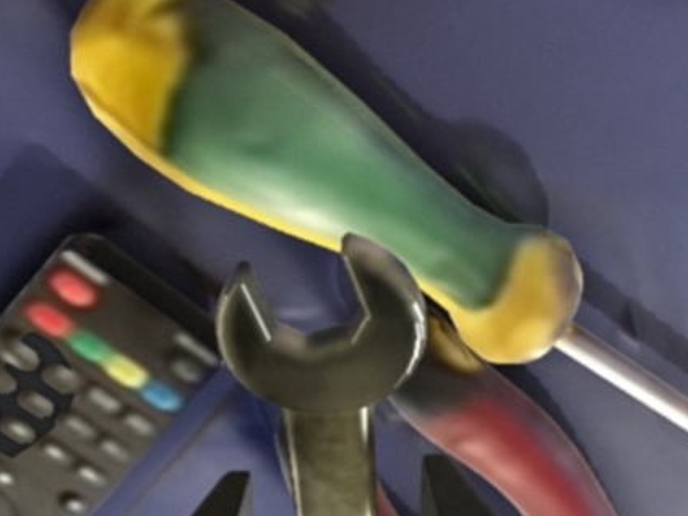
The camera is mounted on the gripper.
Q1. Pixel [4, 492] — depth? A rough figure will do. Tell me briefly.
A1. About 19 cm.

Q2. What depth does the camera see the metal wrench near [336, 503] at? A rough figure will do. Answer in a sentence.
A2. The camera is 11 cm from the metal wrench near [336, 503].

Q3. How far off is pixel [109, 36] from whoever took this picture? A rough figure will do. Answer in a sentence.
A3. That's 14 cm.

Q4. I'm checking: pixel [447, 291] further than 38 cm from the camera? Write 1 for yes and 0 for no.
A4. 0

